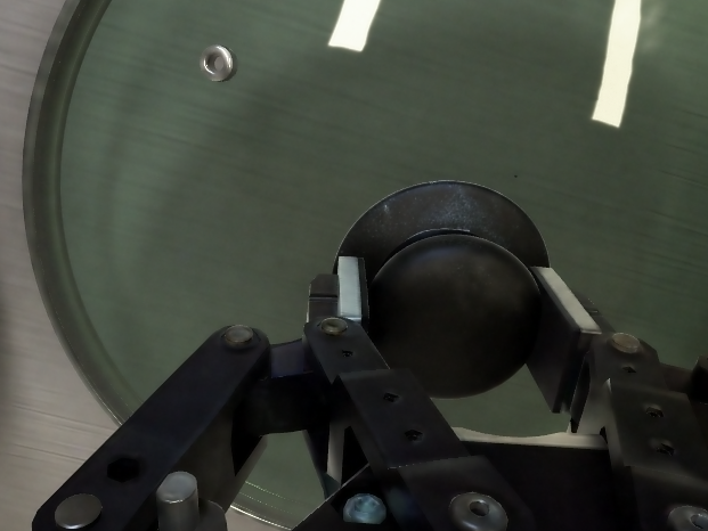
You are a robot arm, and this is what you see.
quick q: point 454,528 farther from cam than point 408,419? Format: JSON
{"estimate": false}

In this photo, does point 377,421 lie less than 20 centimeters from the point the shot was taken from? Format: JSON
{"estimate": true}

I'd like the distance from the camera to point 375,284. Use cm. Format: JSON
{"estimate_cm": 15.1}

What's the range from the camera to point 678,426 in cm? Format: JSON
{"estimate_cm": 9.7}

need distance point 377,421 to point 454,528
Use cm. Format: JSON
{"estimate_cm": 2.3}

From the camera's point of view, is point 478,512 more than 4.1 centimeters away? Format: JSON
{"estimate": true}

